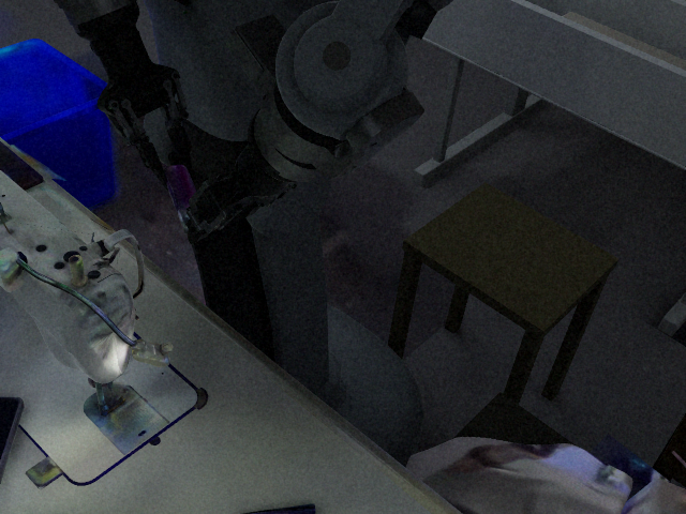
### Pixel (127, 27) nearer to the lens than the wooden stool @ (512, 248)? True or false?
true

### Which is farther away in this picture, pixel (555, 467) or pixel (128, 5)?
pixel (555, 467)

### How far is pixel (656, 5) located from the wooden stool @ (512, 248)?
0.86 meters

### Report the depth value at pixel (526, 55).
2.03 meters

